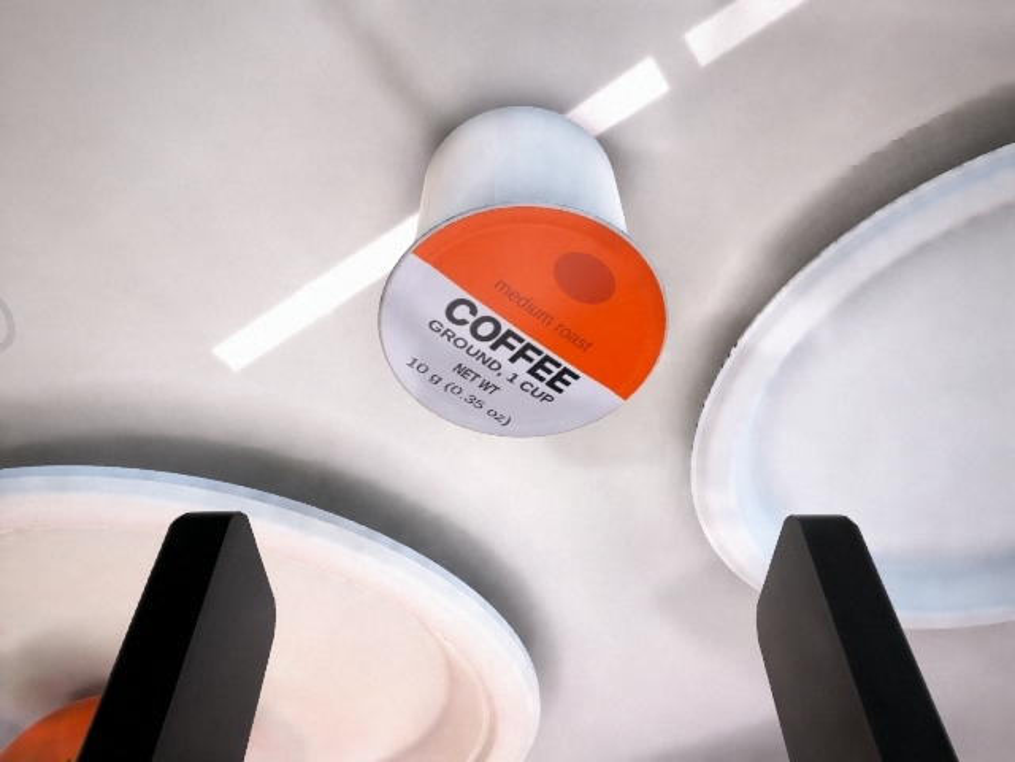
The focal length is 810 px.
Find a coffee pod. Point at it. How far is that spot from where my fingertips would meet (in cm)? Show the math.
Where the fingertips would meet: at (513, 529), depth ≈ 9.5 cm
Coffee pod: at (538, 315), depth ≈ 12.4 cm
Forward = object depth − fingertip depth = 12.4 − 9.5 = 2.9 cm
Right of the fingertips ≈ 0.4 cm
Down from the fingertips ≈ -2.8 cm
Straight-line distance = √(forward² + right² + down²) = √(2.9² + 0.4² + (-2.8)²) = 4.1 cm
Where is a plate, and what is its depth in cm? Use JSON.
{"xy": [124, 473], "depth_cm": 18.9}
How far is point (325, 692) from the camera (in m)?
0.277
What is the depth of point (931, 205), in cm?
14.7
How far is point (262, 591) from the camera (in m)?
0.092
